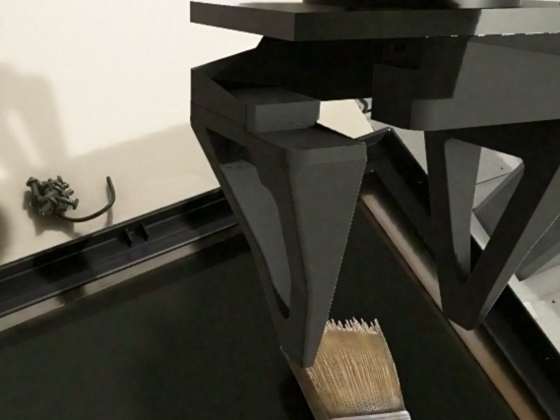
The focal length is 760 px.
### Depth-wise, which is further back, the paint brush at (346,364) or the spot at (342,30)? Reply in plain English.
The paint brush at (346,364) is deeper.

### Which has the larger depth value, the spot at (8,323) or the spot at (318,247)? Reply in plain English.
the spot at (8,323)

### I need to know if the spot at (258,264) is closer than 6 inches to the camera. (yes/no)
No.

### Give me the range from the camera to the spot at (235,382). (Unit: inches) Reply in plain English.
11 inches.

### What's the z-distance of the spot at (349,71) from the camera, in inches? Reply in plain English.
Approximately 9 inches.

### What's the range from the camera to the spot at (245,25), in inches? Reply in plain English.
I'd estimate 7 inches.

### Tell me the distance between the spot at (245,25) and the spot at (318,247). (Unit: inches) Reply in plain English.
It comes to 2 inches.

